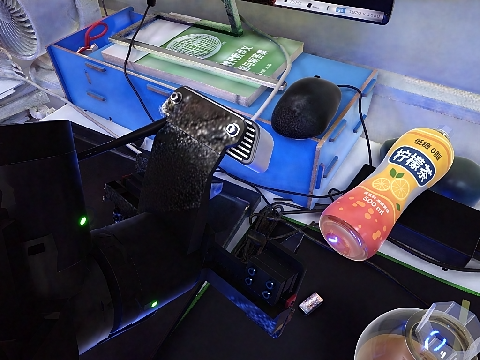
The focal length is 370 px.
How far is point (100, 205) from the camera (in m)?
0.473
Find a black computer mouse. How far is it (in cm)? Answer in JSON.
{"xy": [309, 115], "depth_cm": 40.8}
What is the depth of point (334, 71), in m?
0.528
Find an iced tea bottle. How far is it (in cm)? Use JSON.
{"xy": [379, 206], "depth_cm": 38.4}
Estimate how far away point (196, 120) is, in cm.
20.5
